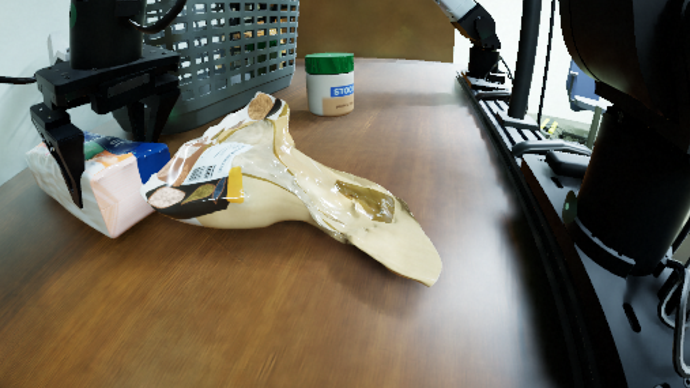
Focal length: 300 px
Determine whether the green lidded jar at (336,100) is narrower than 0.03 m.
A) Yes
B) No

B

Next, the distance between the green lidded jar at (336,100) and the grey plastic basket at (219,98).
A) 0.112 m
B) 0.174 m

B

